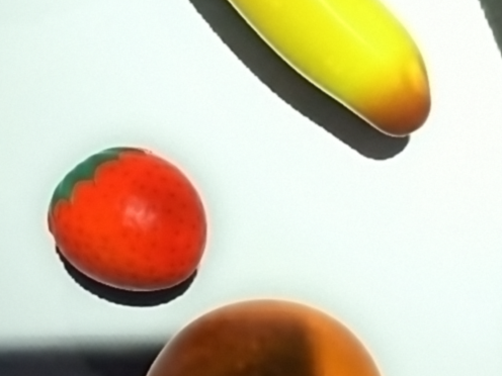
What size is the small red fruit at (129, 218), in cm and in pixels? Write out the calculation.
Physical size ≈ 4.5 cm
Edge pixels: (58, 183), (202, 255)
Apparent size = √((202 - 58)² + (255 - 183)²) = 161 px
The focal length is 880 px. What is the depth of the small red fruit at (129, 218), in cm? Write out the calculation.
Distance from the camera = focal length × physical size / apparent size = 880 × 4.5 / 161 = 24.6 cm
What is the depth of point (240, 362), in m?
0.223
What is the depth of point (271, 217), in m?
0.283
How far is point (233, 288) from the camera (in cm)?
28.4
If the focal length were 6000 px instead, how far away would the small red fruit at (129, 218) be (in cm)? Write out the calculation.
Distance from the camera = focal length × physical size / apparent size = 6000 × 4.5 / 161 = 167.7 cm
